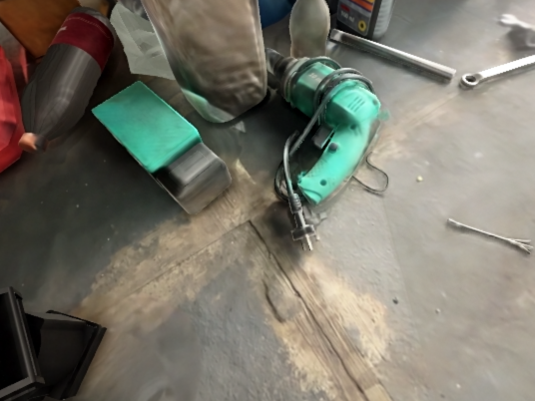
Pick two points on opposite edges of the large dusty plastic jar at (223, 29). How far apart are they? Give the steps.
Physical size: about 13.1 cm
Opposite edges: (157, 38), (261, 25)
Size in pixels = sqrt((261 - 157)^2 + (38 - 25)^2) = 105 px
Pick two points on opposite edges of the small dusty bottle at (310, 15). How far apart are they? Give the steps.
Physical size: about 5.3 cm
Opposite edges: (290, 15), (329, 15)
Size in pixels = 329 - 290 = 39 px
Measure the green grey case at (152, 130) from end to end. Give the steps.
Physical size: about 19.9 cm
Opposite edges: (117, 93), (215, 197)
Size in pixels = sqrt((215 - 117)^2 + (197 - 93)^2) = 143 px
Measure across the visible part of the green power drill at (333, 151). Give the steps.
Physical size: about 17.1 cm
Opposite edges: (307, 200), (367, 90)
Size in pixels = sqrt((367 - 307)^2 + (200 - 90)^2) = 125 px
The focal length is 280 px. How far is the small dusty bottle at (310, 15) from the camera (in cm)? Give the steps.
Depth = focal length * physical size / size in pixels = 280 * 5.3 / 39 = 38.1 cm
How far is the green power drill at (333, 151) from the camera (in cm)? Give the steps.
Depth = focal length * physical size / size in pixels = 280 * 17.1 / 125 = 38.3 cm
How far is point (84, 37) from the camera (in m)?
0.46
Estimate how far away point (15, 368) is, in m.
0.21
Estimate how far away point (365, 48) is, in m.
0.50
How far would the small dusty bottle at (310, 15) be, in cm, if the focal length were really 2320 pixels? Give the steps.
Depth = focal length * physical size / size in pixels = 2320 * 5.3 / 39 = 315.3 cm
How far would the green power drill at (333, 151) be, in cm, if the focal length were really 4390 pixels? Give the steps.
Depth = focal length * physical size / size in pixels = 4390 * 17.1 / 125 = 600.6 cm
